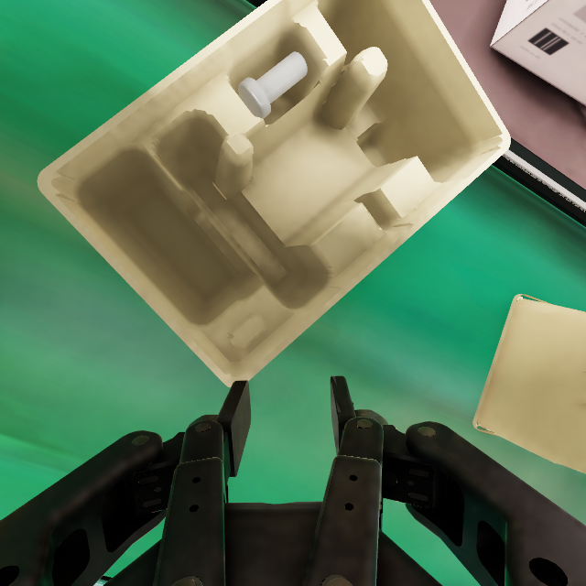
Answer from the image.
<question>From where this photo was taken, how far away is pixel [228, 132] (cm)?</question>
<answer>18.8</answer>
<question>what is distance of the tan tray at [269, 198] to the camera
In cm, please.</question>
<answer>25.6</answer>
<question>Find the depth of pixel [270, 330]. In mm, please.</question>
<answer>202</answer>
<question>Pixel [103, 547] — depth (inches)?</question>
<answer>3.7</answer>
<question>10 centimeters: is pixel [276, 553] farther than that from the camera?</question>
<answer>no</answer>
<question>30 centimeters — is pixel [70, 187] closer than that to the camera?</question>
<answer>yes</answer>
